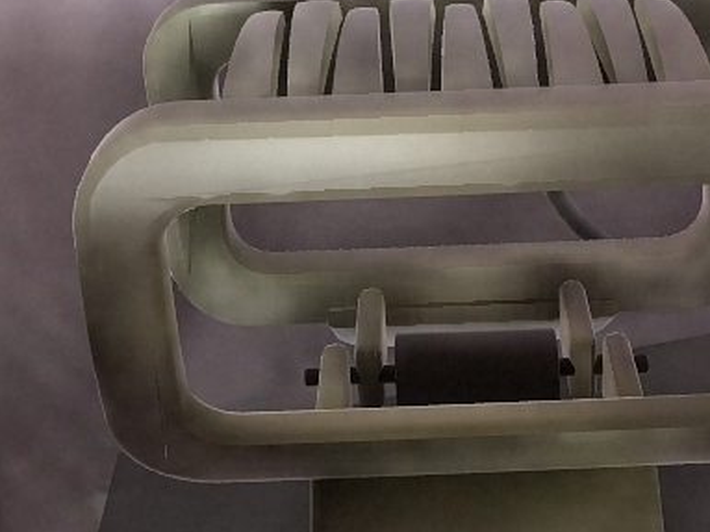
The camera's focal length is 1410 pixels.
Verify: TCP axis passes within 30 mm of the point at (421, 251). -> yes
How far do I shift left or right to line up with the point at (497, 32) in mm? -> right by 3
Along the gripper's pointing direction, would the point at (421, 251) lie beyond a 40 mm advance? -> no
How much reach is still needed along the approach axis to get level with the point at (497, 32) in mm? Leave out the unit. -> 13
